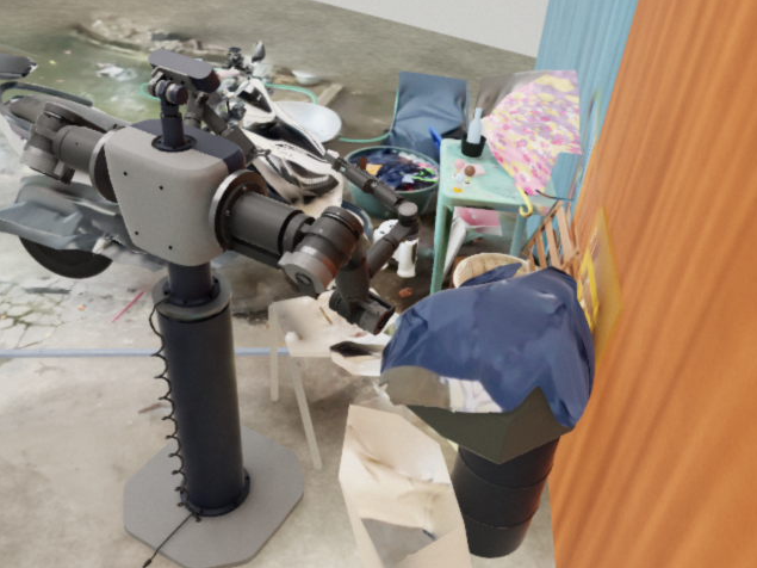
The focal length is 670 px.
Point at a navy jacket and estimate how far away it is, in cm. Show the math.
Location: (467, 358)
Opposite edges: (396, 326), (593, 350)
Size in pixels = √((593 - 396)² + (350 - 326)²) = 198 px
Actual size ≈ 52.6 cm
Distance from the camera = focal length × actual size / size in pixels = 670 × 52.6 / 198 = 178.0 cm
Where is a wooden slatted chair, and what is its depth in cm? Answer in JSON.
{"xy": [566, 236], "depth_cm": 239.1}
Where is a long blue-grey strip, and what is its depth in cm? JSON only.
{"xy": [20, 355], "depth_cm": 252.2}
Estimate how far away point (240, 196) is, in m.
1.388
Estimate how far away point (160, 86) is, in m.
1.338
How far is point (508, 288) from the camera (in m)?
1.744
